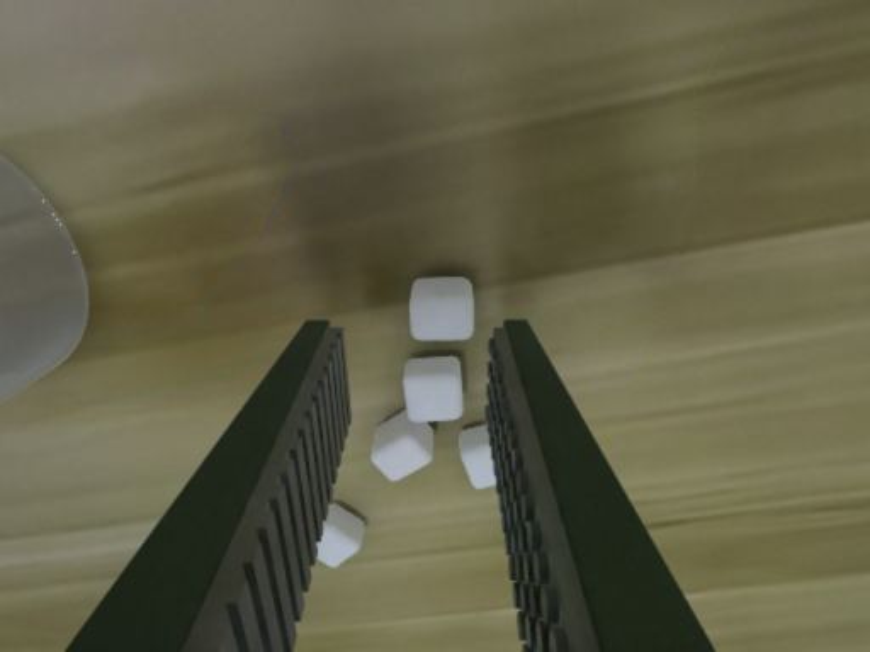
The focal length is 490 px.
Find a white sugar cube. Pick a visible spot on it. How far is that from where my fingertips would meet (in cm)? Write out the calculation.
Where the fingertips would meet: at (417, 378), depth ≈ 9.9 cm
White sugar cube: at (446, 309), depth ≈ 12.2 cm
Forward = object depth - fingertip depth = 12.2 - 9.9 = 2.3 cm
Right of the fingertips ≈ 0.6 cm
Down from the fingertips ≈ -1.5 cm
Straight-line distance = sqrt(forward^2 + right^2 + down^2) = sqrt(2.3^2 + 0.6^2 + (-1.5)^2) = 2.8 cm
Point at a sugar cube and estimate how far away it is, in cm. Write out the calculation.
Location: (437, 374)
Edge pixels: (430, 358), (435, 421)
Span in the image = sqrt((435 - 430)^2 + (421 - 358)^2) = 63 px
Real span ≈ 1.8 cm
Depth = focal length * real span / span in the image = 490 * 1.8 / 63 = 14.0 cm
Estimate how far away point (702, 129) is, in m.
0.12
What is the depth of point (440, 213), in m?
0.13
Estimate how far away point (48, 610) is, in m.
0.21
